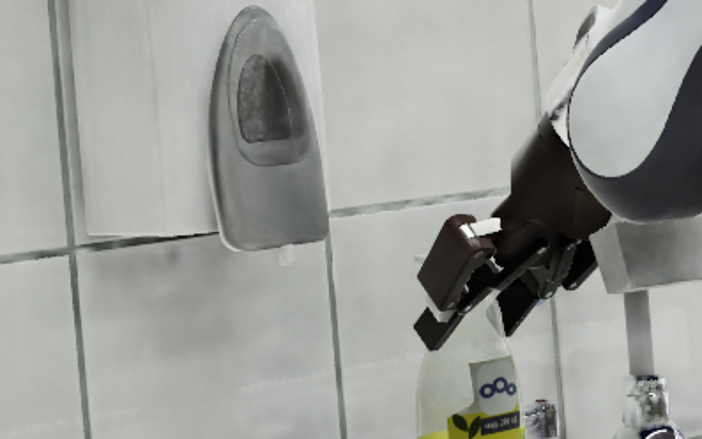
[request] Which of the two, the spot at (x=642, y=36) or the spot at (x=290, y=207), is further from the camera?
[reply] the spot at (x=290, y=207)
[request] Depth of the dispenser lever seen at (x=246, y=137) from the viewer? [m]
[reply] 1.58 meters
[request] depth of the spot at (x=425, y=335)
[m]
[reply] 1.63 meters
